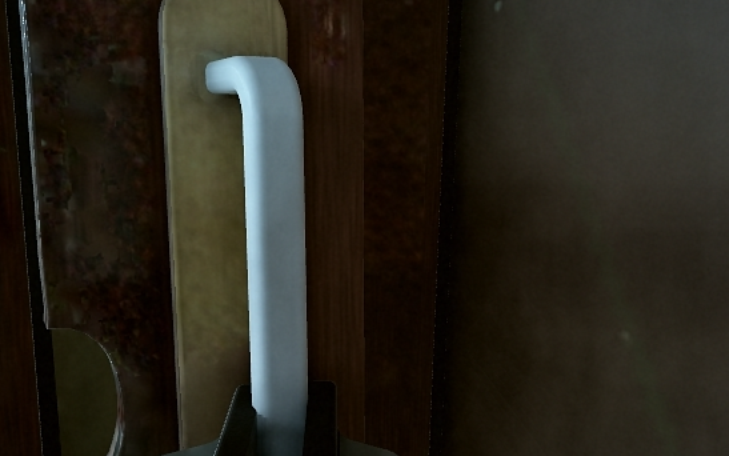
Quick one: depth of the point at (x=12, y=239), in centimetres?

approx. 23.9 cm

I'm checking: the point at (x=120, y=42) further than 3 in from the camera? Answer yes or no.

yes

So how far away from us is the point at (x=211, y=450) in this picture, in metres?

approx. 0.134 m

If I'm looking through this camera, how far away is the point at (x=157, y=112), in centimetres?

approx. 15.7 cm

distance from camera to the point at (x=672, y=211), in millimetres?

approx. 235 mm

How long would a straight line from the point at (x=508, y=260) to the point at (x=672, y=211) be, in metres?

approx. 0.085 m

